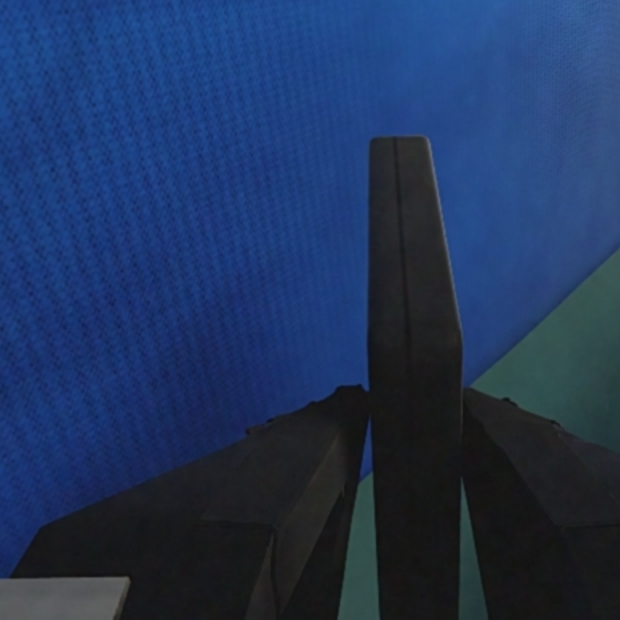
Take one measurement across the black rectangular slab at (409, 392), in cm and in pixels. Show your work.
Actual size: about 1.4 cm
Edges: (369, 392), (462, 392)
Apparent size = 462 - 369 = 93 px
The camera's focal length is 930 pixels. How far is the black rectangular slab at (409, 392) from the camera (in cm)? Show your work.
Distance from the camera = focal length * actual size / apparent size = 930 * 1.4 / 93 = 14.0 cm
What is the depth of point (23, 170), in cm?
18.1
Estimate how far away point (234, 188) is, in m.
0.239
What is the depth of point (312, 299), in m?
0.284
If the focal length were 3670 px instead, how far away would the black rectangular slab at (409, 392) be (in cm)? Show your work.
Distance from the camera = focal length * actual size / apparent size = 3670 * 1.4 / 93 = 55.2 cm
